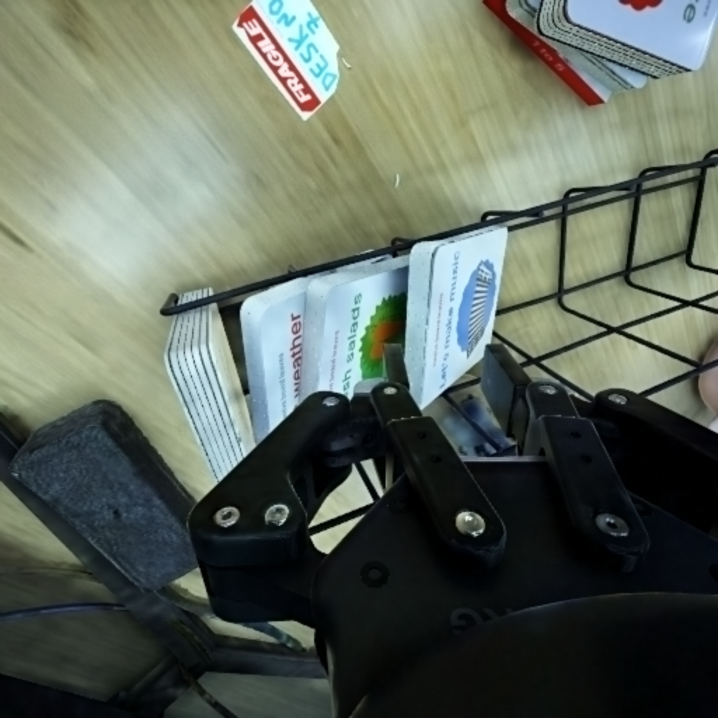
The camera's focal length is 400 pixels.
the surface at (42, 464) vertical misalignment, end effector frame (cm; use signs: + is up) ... -6
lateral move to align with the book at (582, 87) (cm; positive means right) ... 10
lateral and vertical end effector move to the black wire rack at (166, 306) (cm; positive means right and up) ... (-12, 2)
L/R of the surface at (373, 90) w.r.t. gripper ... left
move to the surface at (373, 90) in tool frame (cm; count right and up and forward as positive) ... (-3, 11, 11)
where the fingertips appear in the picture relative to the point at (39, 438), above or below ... above
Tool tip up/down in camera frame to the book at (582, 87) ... up
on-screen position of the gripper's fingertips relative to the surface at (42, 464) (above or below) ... above
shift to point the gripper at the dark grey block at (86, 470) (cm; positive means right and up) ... (-18, -7)
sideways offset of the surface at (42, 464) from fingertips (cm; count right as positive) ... -20
